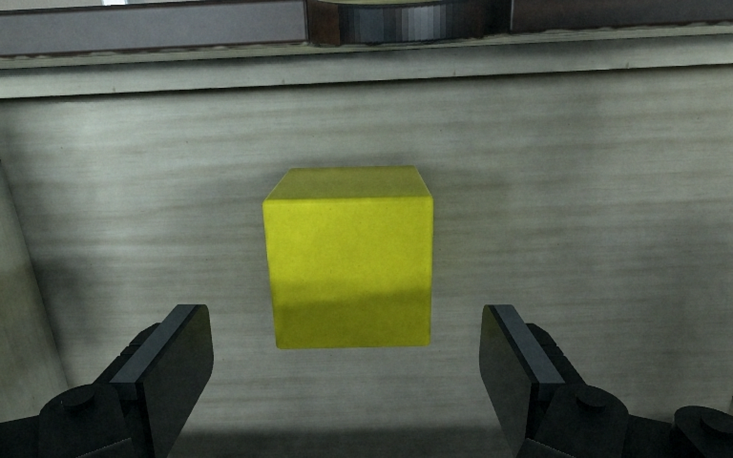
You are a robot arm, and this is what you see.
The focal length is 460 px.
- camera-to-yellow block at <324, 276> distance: 14 cm.
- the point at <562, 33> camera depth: 10 cm.
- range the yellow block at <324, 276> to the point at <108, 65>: 8 cm.
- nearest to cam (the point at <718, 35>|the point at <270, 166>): The point at <718, 35>.
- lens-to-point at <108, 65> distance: 13 cm.
